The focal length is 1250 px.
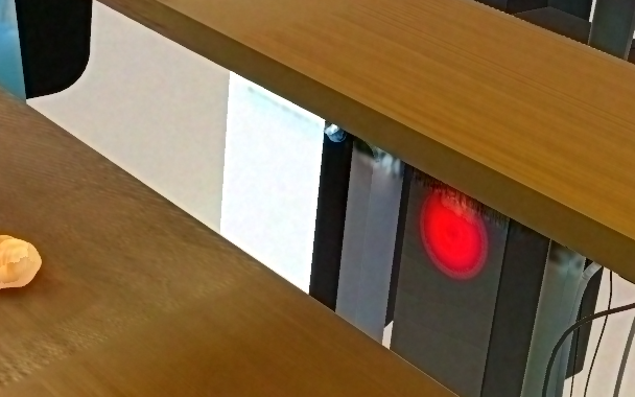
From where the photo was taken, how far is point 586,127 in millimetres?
438

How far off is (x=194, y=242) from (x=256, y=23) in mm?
134

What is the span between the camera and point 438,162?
41.8 cm

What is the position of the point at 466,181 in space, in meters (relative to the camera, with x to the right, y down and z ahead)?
(0.049, -0.006, 0.410)

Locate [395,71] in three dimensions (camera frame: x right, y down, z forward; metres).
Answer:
(0.029, -0.048, 0.472)

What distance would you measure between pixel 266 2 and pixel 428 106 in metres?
0.12

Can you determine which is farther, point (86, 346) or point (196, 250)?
point (196, 250)

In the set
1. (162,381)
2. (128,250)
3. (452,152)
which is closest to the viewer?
(452,152)

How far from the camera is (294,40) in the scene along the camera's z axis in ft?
1.62

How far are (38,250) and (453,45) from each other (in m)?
0.21

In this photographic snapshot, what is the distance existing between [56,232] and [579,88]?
0.26m

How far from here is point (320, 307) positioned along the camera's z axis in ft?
1.82

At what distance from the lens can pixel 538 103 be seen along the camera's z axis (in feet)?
1.49

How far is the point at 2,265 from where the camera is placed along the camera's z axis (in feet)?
1.76

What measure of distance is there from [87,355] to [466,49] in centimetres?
19.5

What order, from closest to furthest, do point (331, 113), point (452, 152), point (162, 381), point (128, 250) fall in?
point (452, 152) → point (331, 113) → point (162, 381) → point (128, 250)

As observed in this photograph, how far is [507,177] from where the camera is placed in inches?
15.60

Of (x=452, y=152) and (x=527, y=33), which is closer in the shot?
(x=452, y=152)

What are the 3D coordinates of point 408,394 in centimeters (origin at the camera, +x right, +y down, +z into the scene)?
(3.7, 7.8, 50.2)

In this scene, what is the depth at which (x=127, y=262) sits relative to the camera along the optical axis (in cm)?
57.8

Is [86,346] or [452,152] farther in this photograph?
[86,346]

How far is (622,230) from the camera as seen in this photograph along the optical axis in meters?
0.37

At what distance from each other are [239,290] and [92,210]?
101 mm
